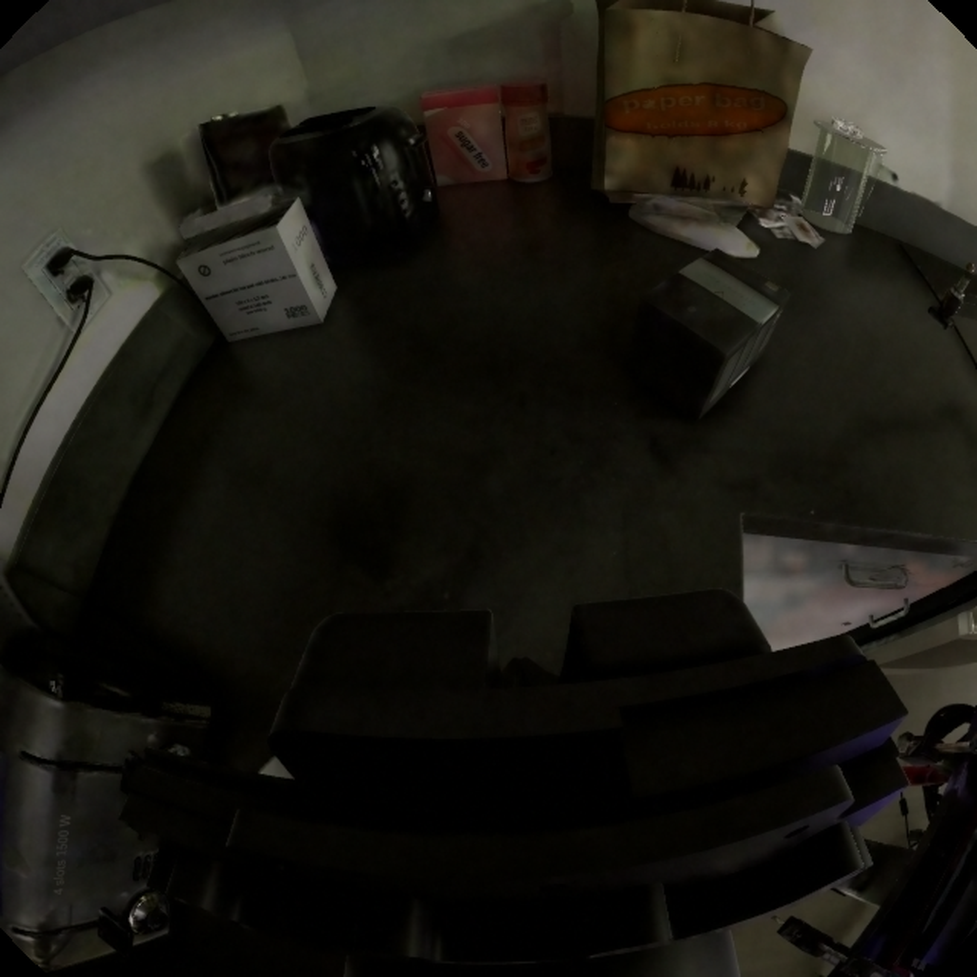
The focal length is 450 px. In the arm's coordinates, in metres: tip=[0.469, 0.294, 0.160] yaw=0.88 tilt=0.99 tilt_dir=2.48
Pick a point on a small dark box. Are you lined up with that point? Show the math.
Small dark box: at (681, 313)
Spot straight below the gripper: (530, 688)
Error right in the image: about 0.142 m
Error up in the image: about 0.243 m
Image right, in the arm's axes = (cos(yaw), sin(yaw)) = (cos(0.88), sin(0.88)) = (0.637, 0.771)
Image up, in the arm's axes = (-sin(yaw), cos(yaw)) = (-0.771, 0.637)
Move = error right * image right + error up * image up = 0.142 * (0.637, 0.771) + 0.243 * (-0.771, 0.637) = (-0.097, 0.264) m
Target = tip + move = (0.469, 0.294) + (-0.097, 0.264) = (0.372, 0.558) m
Length of the move = sqrt((-0.097)^2 + 0.264^2) = 0.281 m
Lined up (within 0.02 m)? 0.281 >= 0.02, so no
